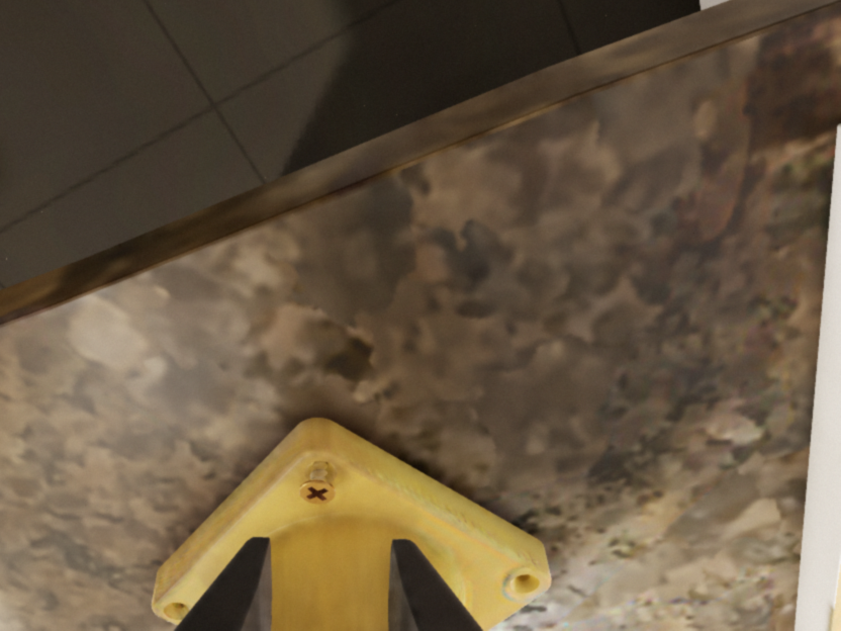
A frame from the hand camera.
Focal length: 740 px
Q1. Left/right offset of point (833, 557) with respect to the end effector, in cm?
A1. Around 9.6 cm right.

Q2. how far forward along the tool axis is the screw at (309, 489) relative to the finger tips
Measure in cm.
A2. Close to 2.0 cm.

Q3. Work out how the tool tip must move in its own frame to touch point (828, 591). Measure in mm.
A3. Go 99 mm right, 30 mm down and 29 mm forward.

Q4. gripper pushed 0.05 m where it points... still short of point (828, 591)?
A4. No

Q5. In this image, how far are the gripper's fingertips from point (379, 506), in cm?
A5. My estimate: 2.9 cm.

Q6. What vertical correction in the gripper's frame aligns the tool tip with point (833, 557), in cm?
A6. In the gripper frame, the vertical correction needed to align with point (833, 557) is 2.0 cm down.

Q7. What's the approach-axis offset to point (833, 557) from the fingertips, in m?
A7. Approx. 0.027 m.

